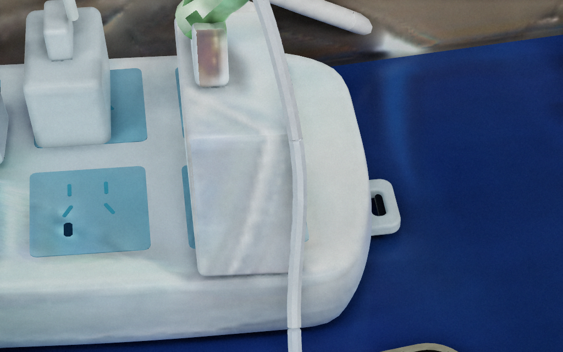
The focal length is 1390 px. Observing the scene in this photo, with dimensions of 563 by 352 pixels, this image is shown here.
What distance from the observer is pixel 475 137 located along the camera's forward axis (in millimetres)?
451

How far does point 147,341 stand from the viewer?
39.3 cm

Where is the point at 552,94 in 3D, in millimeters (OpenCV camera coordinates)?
(91, -27, 465)

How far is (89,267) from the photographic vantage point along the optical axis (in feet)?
1.205

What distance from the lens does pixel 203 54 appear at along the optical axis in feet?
1.091

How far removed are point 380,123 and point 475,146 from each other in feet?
0.106

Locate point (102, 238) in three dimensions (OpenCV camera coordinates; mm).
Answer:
(-48, 17, 374)

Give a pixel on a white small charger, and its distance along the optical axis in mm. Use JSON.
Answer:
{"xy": [49, 90], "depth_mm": 385}

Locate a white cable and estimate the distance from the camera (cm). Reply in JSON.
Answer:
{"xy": [302, 179], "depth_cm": 32.5}

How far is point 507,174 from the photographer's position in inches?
17.25

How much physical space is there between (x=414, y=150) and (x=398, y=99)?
25 millimetres

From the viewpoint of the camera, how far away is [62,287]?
363 mm

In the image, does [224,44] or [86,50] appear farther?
[86,50]

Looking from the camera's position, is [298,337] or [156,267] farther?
[156,267]

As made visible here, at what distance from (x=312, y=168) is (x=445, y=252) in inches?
2.04

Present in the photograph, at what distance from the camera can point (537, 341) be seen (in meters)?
0.390

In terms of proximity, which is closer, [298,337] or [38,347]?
[298,337]

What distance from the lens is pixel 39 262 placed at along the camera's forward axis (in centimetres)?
36.9

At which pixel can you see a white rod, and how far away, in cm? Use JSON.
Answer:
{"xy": [336, 11], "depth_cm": 45.8}

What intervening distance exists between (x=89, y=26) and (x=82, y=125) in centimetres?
2.9
